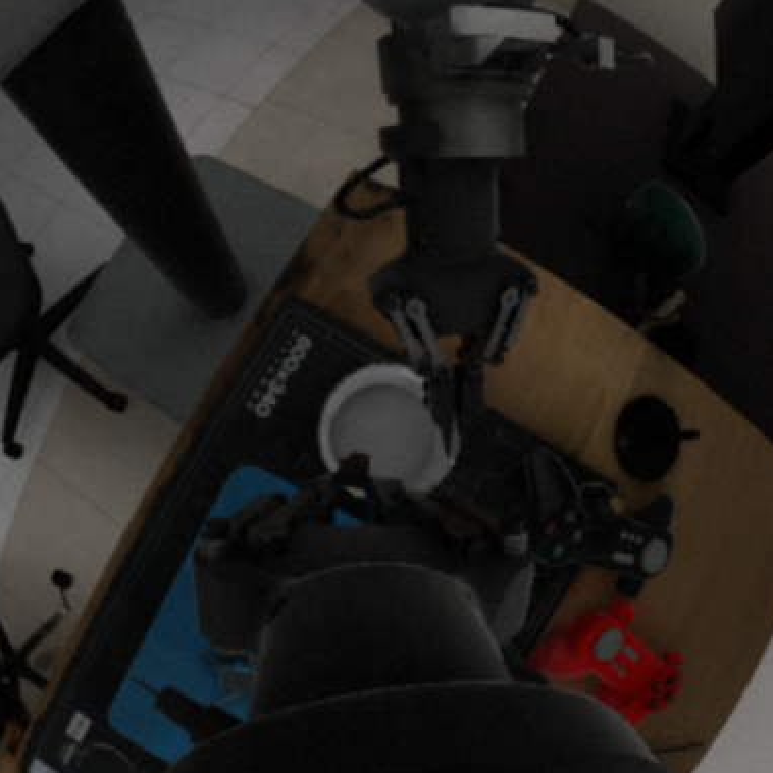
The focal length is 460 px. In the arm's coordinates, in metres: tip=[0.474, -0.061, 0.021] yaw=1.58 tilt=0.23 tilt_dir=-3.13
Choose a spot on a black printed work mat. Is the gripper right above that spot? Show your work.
Black printed work mat: at (284, 415)
Going straight down, the gripper lands at: (342, 468)
Error right in the image ~ -0.044 m
Error up in the image ~ 0.041 m
Image right, in the arm's axes = (cos(yaw), sin(yaw)) = (cos(1.58), sin(1.58)) = (-0.009, 1.000)
Image up, in the arm's axes = (-sin(yaw), cos(yaw)) = (-1.000, -0.009)
Move = error right * image right + error up * image up = -0.044 * (-0.009, 1.000) + 0.041 * (-1.000, -0.009) = (-0.041, -0.044) m
New position = tip + move = (0.474, -0.061) + (-0.041, -0.044) = (0.433, -0.105) m
Length of the move = sqrt((-0.041)**2 + (-0.044)**2) = 0.060 m
Lined up (within 0.02 m)? 0.060 >= 0.02, so no
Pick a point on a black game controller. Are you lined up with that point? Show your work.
Black game controller: at (584, 533)
Going straight down, the gripper lands at: (342, 468)
Error right in the image ~ 0.182 m
Error up in the image ~ -0.057 m
Image right, in the arm's axes = (cos(yaw), sin(yaw)) = (cos(1.58), sin(1.58)) = (-0.009, 1.000)
Image up, in the arm's axes = (-sin(yaw), cos(yaw)) = (-1.000, -0.009)
Move = error right * image right + error up * image up = 0.182 * (-0.009, 1.000) + (-0.057) * (-1.000, -0.009) = (0.055, 0.183) m
New position = tip + move = (0.474, -0.061) + (0.055, 0.183) = (0.529, 0.122) m
Length of the move = sqrt(0.055**2 + 0.183**2) = 0.191 m
Lined up (within 0.02 m)? 0.191 >= 0.02, so no
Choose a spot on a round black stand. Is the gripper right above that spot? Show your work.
Round black stand: at (657, 453)
Going straight down, the gripper lands at: (342, 468)
Error right in the image ~ 0.288 m
Error up in the image ~ -0.004 m
Image right, in the arm's axes = (cos(yaw), sin(yaw)) = (cos(1.58), sin(1.58)) = (-0.009, 1.000)
Image up, in the arm's axes = (-sin(yaw), cos(yaw)) = (-1.000, -0.009)
Move = error right * image right + error up * image up = 0.288 * (-0.009, 1.000) + (-0.004) * (-1.000, -0.009) = (0.001, 0.288) m
New position = tip + move = (0.474, -0.061) + (0.001, 0.288) = (0.475, 0.227) m
Length of the move = sqrt(0.001**2 + 0.288**2) = 0.288 m
Lined up (within 0.02 m)? 0.288 >= 0.02, so no
